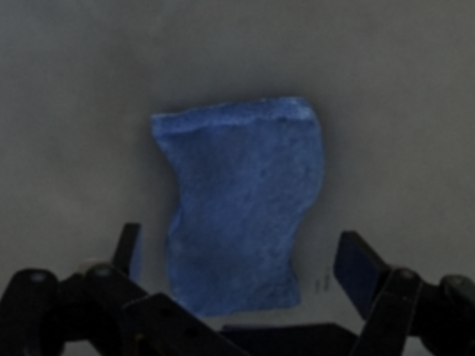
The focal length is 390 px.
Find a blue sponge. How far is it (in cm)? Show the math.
Pixel: (220, 252)
Edge pixels: (174, 214), (315, 200)
Size in the image = sqrt((315 - 174)^2 + (214 - 200)^2) = 142 px
True size: about 6.3 cm
Depth = focal length * true size / size in the image = 390 * 6.3 / 142 = 17.3 cm
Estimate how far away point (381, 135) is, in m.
0.17
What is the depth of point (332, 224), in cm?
19.5
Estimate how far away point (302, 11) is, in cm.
14.2
